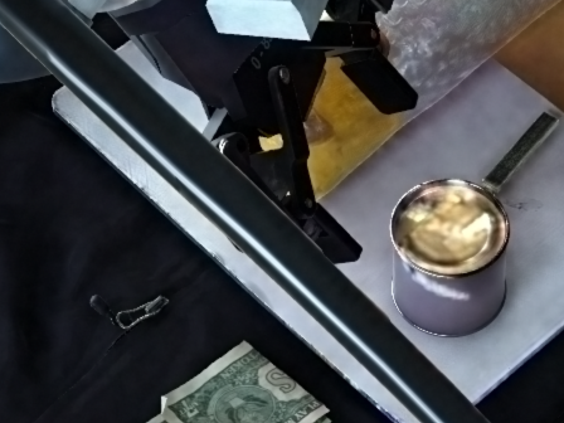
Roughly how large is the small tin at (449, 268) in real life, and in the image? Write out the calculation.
Actual size ≈ 7.9 cm
Edge pixels: (449, 179), (449, 337)
Size in pixels = 337 − 179 = 158 px
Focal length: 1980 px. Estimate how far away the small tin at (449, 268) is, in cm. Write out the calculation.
Distance = focal length × actual size ÷ size in pixels = 1980 × 7.9 ÷ 158 = 99.0 cm
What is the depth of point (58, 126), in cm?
108.8
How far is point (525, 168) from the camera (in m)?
1.05
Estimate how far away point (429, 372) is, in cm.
40.8
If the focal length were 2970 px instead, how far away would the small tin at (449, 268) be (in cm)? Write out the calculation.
Distance = focal length × actual size ÷ size in pixels = 2970 × 7.9 ÷ 158 = 148.5 cm
